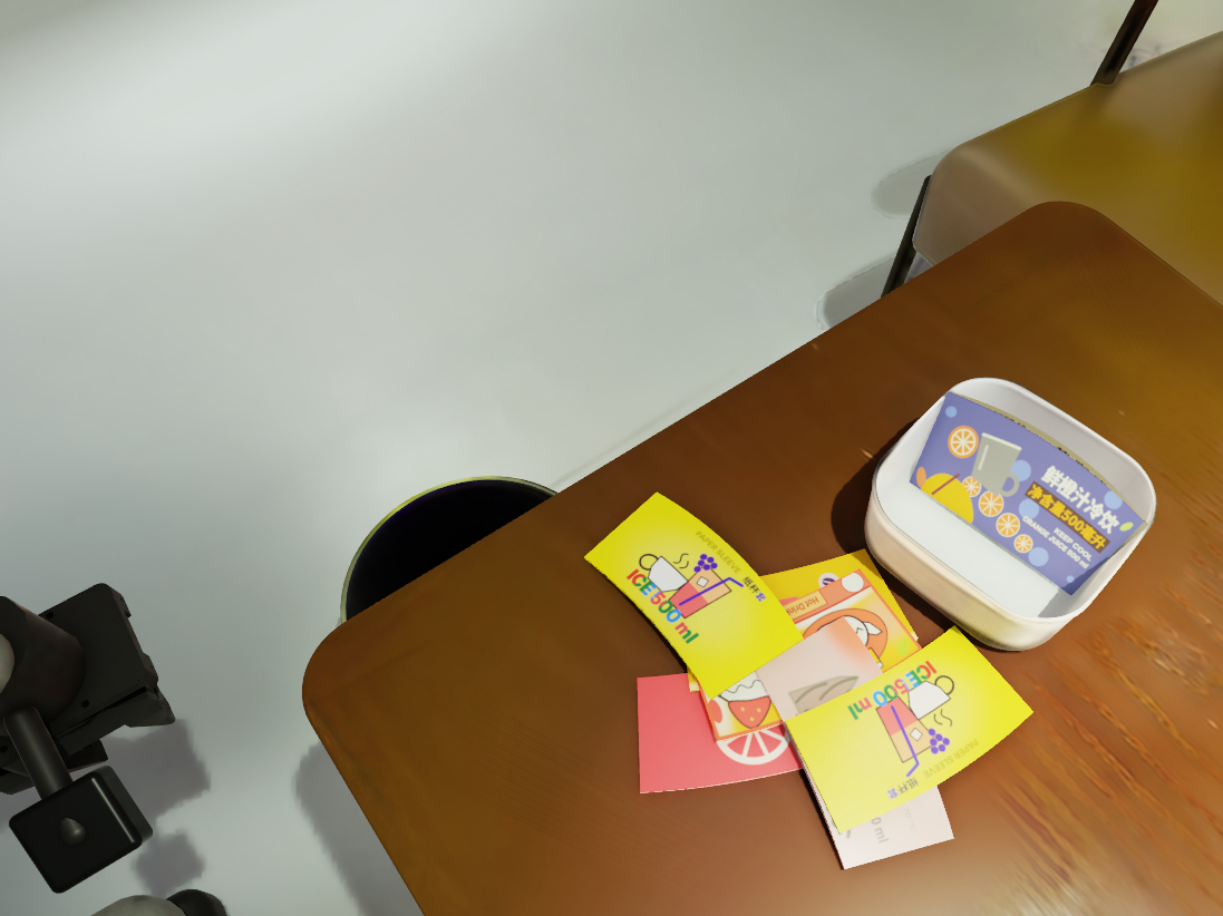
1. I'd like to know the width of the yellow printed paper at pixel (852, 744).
5.9 cm
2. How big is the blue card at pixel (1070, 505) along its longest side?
11.5 cm
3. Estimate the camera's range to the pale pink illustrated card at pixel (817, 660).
48.7 cm
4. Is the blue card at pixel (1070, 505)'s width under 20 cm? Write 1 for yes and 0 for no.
1
